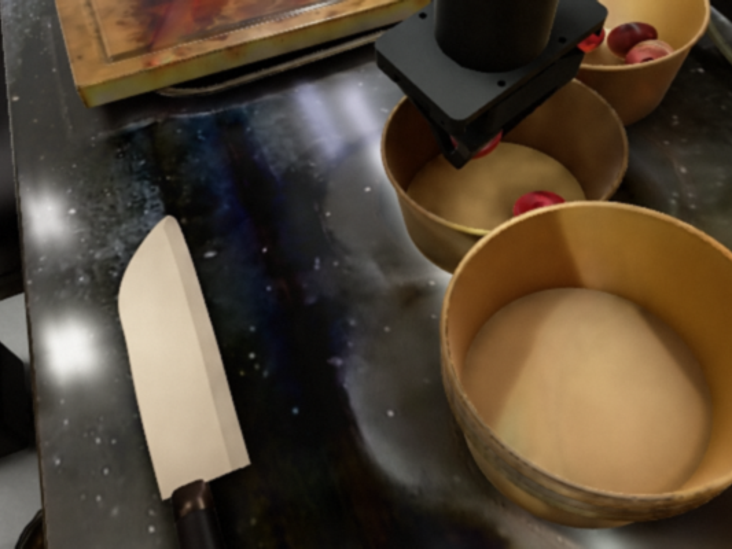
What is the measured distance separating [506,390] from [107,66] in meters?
0.375

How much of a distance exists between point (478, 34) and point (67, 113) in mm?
373

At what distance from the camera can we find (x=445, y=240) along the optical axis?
36.7cm

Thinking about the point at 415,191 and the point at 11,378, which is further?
the point at 11,378

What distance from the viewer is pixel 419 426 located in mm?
348

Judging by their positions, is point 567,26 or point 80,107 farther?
point 80,107

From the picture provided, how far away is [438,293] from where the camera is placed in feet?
1.295

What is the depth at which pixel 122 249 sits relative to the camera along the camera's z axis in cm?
43.7

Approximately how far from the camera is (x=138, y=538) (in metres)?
0.329

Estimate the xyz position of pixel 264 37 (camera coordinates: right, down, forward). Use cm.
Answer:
(-7.8, -18.3, 50.2)

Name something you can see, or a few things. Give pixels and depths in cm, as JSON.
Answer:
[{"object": "paper bowl", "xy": [643, 324], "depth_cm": 33.7}, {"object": "large kitchen knife", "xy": [180, 347], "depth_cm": 38.3}]

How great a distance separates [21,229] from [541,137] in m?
0.367

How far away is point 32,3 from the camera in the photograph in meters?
0.620

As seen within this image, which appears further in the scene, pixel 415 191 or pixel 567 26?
pixel 415 191

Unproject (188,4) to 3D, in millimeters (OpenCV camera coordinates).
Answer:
(-145, -220, 531)

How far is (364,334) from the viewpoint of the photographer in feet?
1.258

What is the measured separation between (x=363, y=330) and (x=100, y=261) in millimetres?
186

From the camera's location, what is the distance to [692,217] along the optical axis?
0.409 metres
